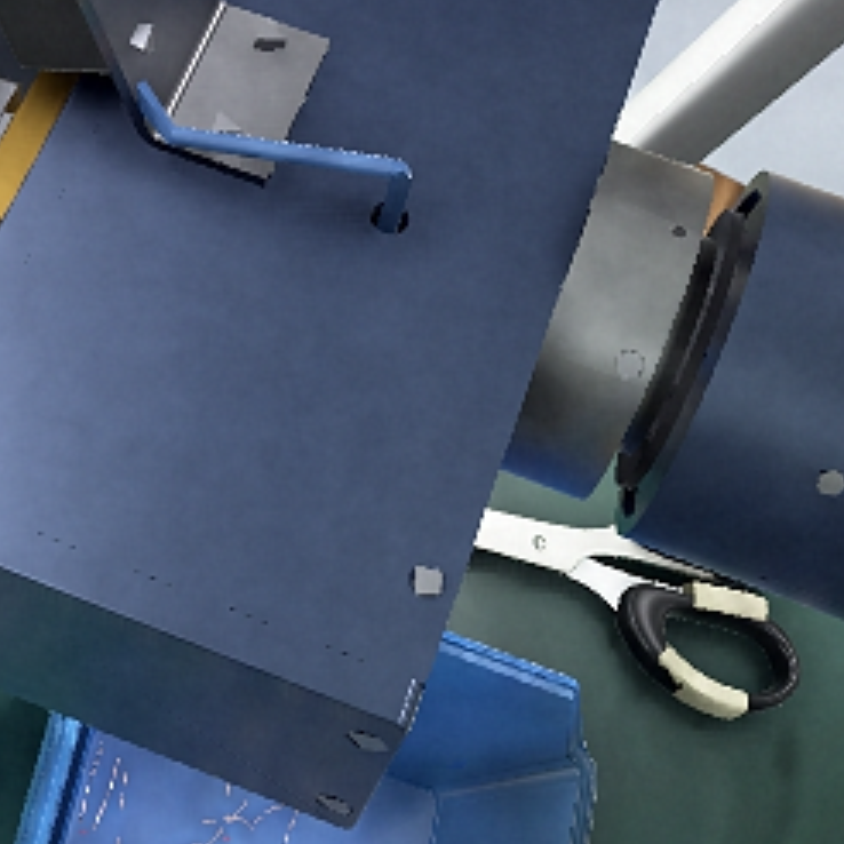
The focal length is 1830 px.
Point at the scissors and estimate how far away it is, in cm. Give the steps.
Pixel: (718, 605)
Opposite edges: (547, 521), (788, 697)
Apparent size = √((788 − 547)² + (697 − 521)²) = 298 px
Actual size ≈ 8.1 cm
Distance from the camera = focal length × actual size / apparent size = 1830 × 8.1 / 298 = 49.7 cm
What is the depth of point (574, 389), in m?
0.248
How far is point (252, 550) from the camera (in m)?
0.225
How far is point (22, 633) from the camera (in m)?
0.236
